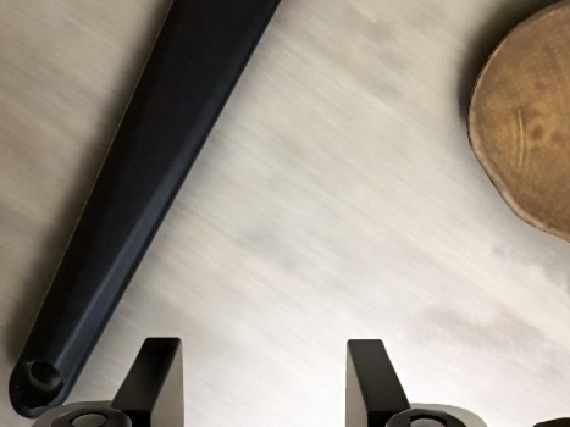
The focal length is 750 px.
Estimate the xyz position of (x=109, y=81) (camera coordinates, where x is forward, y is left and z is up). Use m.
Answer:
(0.241, 0.057, 0.043)

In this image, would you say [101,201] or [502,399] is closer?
[101,201]

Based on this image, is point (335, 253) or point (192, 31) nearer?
point (192, 31)

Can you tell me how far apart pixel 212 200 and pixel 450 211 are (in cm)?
8.1

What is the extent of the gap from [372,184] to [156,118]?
7.5 centimetres

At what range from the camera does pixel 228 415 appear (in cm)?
27.6

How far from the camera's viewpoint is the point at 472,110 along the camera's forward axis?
235 millimetres

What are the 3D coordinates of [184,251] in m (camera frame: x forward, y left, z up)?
(0.258, 0.034, -0.013)

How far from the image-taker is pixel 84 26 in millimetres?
236

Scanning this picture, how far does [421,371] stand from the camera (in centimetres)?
27.3

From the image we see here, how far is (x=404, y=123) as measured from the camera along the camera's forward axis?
248mm

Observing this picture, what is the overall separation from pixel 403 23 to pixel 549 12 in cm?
4.4

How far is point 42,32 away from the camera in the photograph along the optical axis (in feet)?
0.774

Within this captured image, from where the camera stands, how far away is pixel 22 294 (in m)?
0.260

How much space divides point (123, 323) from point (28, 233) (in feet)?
0.149

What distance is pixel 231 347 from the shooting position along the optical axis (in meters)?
0.268
